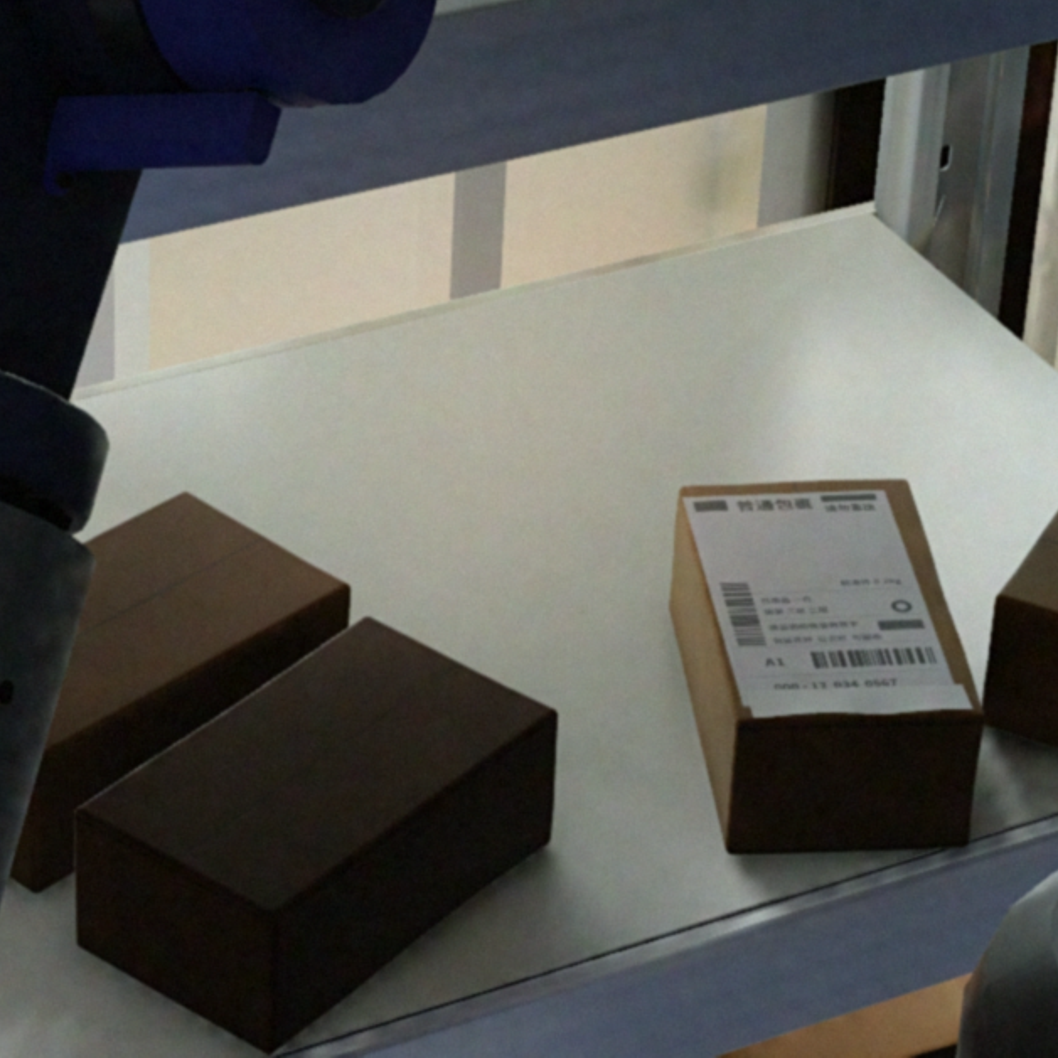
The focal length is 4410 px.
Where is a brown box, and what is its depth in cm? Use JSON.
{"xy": [374, 777], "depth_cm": 142.7}
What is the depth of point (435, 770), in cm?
143.1
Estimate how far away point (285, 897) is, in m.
1.372
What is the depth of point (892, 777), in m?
1.480
